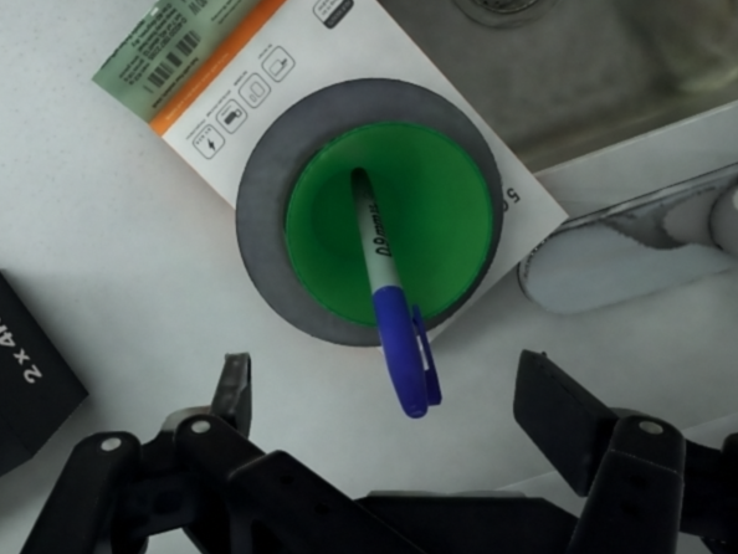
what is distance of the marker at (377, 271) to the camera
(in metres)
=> 0.195 m
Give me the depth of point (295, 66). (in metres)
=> 0.240 m
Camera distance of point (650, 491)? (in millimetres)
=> 92 mm
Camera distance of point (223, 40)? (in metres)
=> 0.230 m
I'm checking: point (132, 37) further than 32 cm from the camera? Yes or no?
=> no
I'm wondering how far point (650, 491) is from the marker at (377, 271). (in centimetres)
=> 11.9 cm
